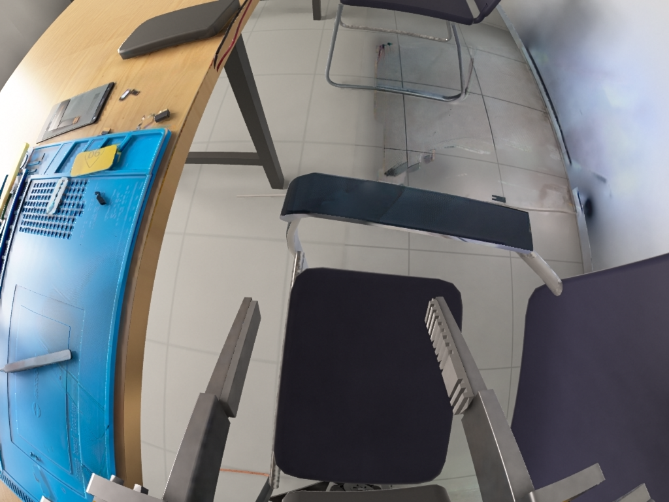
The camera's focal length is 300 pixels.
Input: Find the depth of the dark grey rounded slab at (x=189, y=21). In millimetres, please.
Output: 274 millimetres
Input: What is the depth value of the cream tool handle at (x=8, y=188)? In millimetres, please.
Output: 216 millimetres
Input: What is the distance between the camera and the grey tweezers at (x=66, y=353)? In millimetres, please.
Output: 180 millimetres
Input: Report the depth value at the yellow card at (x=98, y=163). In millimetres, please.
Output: 225 millimetres
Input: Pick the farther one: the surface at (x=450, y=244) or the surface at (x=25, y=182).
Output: the surface at (x=450, y=244)
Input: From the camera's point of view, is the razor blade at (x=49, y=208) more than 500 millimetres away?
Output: no
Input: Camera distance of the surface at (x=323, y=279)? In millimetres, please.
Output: 493 millimetres
